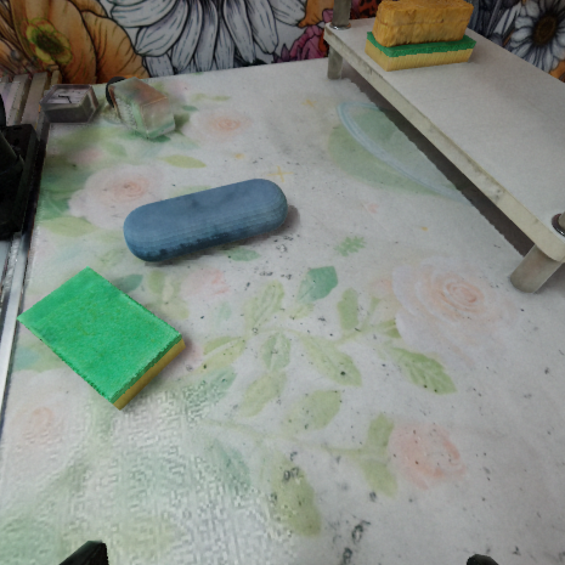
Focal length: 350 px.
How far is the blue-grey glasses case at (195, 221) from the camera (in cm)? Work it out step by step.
Actual size ≈ 15.4 cm
Endpoints: (125, 239), (286, 199)
Apparent size = √((286 − 125)² + (239 − 199)²) = 166 px
Distance = focal length × actual size / apparent size = 350 × 15.4 / 166 = 32.5 cm
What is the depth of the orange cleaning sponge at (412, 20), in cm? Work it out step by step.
Actual size ≈ 11.1 cm
Endpoints: (374, 24), (471, 15)
Apparent size = √((471 − 374)² + (24 − 15)²) = 97 px
Distance = focal length × actual size / apparent size = 350 × 11.1 / 97 = 40.1 cm
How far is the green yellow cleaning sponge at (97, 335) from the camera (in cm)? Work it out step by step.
Actual size ≈ 6.8 cm
Endpoints: (70, 366), (132, 297)
Apparent size = √((132 − 70)² + (366 − 297)²) = 93 px
Distance = focal length × actual size / apparent size = 350 × 6.8 / 93 = 25.6 cm
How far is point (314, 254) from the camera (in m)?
0.340
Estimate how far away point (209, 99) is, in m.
0.525
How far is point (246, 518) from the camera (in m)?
0.213
